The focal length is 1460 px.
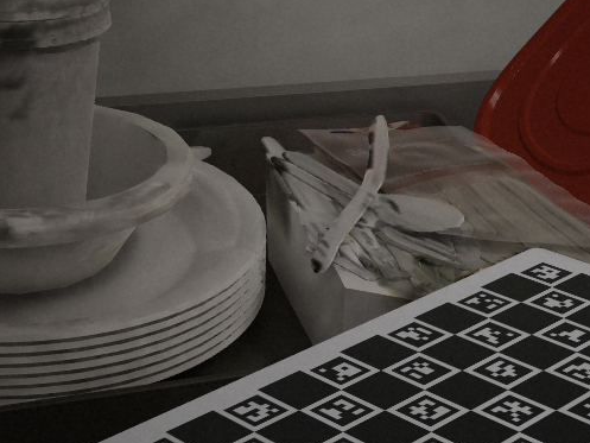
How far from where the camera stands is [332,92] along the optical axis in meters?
0.829

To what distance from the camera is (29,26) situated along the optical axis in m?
0.598

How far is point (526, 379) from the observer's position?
0.501m

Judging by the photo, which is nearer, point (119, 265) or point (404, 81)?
point (119, 265)

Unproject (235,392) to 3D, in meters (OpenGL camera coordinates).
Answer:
(-0.020, -0.057, -0.492)

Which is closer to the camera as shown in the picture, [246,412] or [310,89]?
[246,412]

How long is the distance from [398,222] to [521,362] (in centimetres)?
14.0

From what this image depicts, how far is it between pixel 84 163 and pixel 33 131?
1.48 inches

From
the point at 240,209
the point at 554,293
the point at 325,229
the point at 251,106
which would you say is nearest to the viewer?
the point at 554,293

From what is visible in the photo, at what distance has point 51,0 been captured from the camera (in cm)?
59.9

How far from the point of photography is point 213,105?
80.8cm

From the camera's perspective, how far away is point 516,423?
472 mm

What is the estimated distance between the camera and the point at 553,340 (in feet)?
1.735

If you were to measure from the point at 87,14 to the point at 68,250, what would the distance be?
99mm

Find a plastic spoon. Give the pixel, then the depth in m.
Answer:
(410, 208), 0.646 m

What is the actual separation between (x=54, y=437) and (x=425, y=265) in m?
0.176

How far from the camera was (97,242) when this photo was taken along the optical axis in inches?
24.34

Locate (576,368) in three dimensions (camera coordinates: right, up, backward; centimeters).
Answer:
(9.8, -5.1, -50.8)

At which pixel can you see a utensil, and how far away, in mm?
[379, 153], 700 mm
